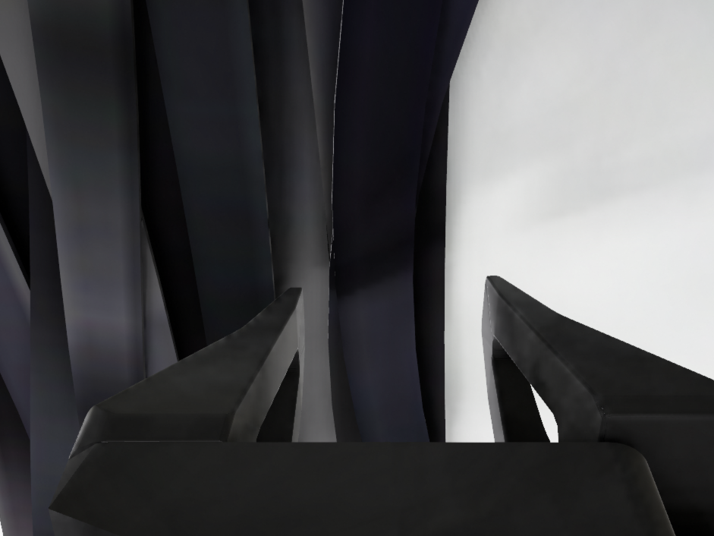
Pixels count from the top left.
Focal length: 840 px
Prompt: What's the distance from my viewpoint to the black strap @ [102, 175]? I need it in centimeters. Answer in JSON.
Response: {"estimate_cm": 16.3}

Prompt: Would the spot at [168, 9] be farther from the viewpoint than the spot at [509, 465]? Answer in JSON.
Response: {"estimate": true}

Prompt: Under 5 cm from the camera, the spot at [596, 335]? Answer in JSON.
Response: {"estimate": false}

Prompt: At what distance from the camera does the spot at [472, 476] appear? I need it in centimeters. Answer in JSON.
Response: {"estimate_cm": 9.8}

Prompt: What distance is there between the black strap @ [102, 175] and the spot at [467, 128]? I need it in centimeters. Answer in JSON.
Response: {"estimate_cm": 7.6}

